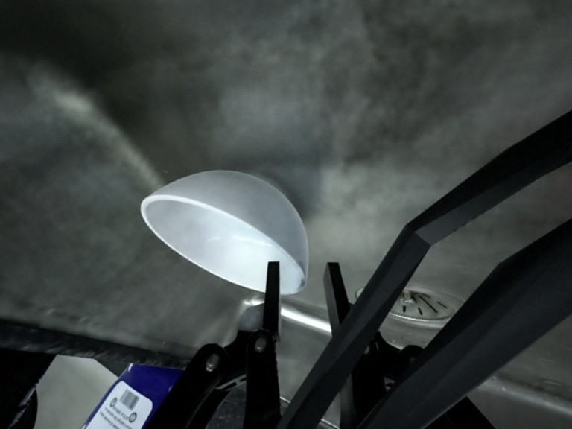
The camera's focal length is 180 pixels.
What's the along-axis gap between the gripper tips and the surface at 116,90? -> 0.068 m
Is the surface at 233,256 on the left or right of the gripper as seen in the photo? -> Left
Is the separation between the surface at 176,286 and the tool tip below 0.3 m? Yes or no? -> Yes
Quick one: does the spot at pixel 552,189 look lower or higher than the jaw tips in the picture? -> Higher
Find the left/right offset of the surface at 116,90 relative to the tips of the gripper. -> 0.116 m left
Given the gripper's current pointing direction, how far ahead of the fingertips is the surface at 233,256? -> 0.044 m
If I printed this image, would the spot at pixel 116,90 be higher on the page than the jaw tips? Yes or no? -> Yes
